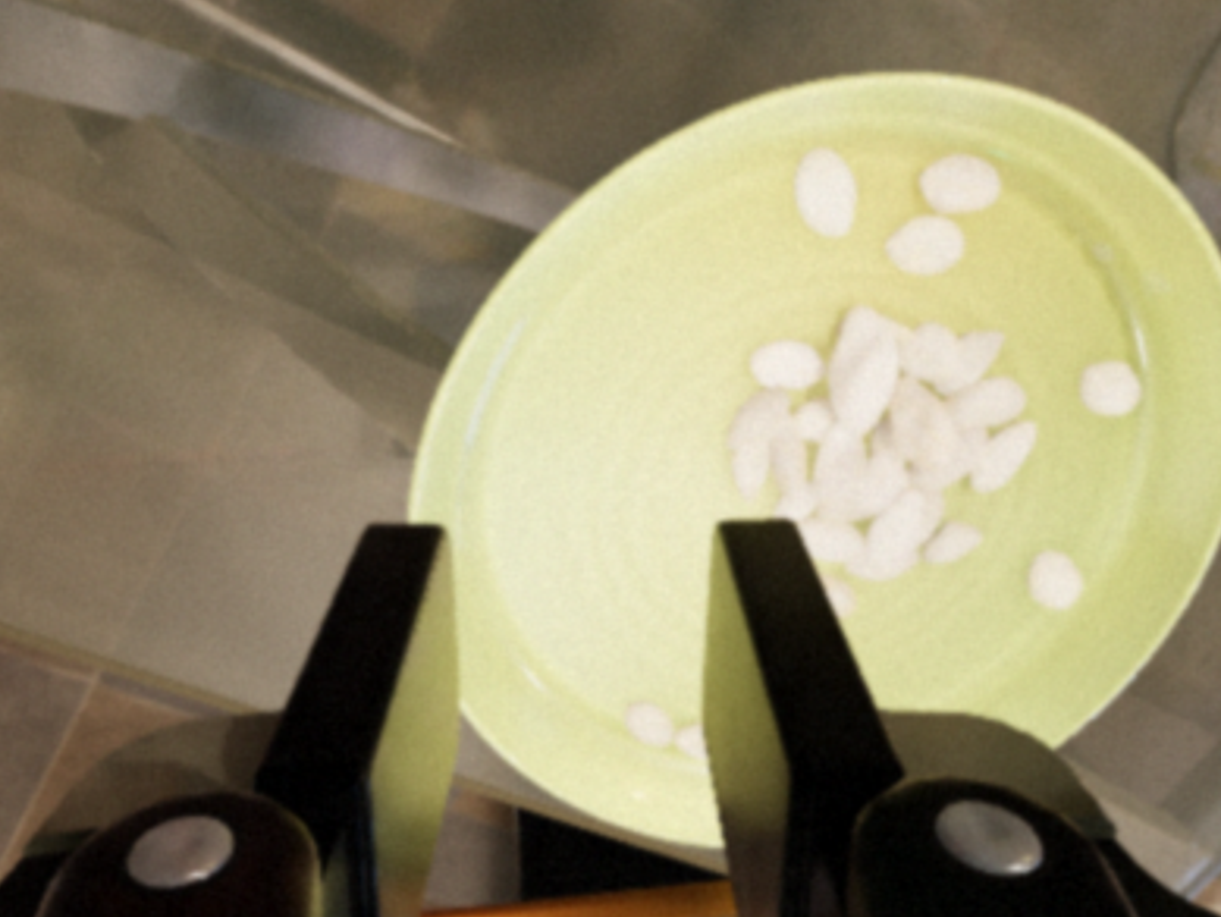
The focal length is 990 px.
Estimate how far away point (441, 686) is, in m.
0.082
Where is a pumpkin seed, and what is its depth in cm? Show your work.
Pixel: (830, 491)
Edges: (818, 505), (851, 439)
Size in the image = √((851 - 818)² + (505 - 439)²) = 74 px
Physical size ≈ 1.7 cm
Depth = focal length · physical size / size in the image = 990 · 1.7 / 74 = 22.7 cm
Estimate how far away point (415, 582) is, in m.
0.075
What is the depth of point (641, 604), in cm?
23.9
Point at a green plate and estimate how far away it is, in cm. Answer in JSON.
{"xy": [575, 375], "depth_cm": 21.1}
